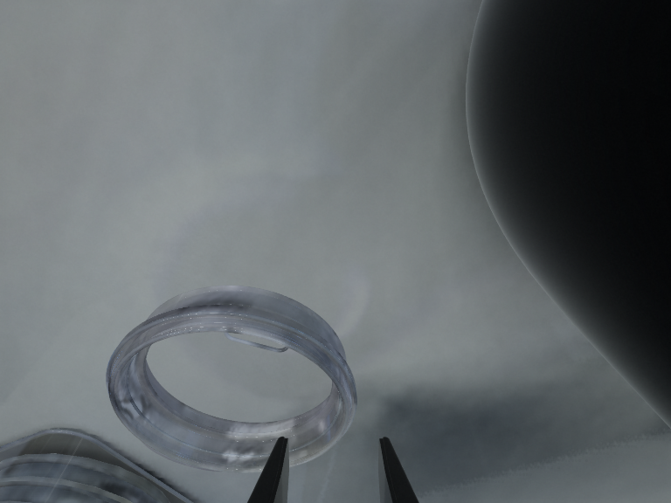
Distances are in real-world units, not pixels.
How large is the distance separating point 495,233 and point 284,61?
7.3 centimetres

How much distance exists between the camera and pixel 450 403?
0.15 meters

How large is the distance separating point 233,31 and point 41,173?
0.06 m

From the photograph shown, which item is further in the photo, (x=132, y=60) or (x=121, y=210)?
(x=121, y=210)

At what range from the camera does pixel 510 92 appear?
1.57 inches

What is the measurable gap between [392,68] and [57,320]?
132 mm

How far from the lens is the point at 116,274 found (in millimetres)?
114

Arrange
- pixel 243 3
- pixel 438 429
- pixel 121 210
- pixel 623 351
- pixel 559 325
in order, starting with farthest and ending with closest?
pixel 438 429 > pixel 559 325 > pixel 121 210 > pixel 243 3 > pixel 623 351

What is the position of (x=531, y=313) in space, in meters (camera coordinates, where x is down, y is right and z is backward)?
(0.021, 0.066, -0.123)

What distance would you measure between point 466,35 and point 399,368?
107mm

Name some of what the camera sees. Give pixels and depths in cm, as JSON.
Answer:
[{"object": "clear plastic ring", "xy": [168, 389], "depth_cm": 12.5}]

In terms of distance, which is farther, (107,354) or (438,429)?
(438,429)

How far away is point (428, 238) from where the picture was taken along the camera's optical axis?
0.11 m

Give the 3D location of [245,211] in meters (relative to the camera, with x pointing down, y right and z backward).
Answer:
(-0.011, -0.025, -0.102)

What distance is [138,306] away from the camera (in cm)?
12.1

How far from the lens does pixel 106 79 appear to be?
8.4 cm

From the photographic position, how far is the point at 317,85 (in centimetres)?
8.5

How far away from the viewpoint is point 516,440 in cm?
16.3
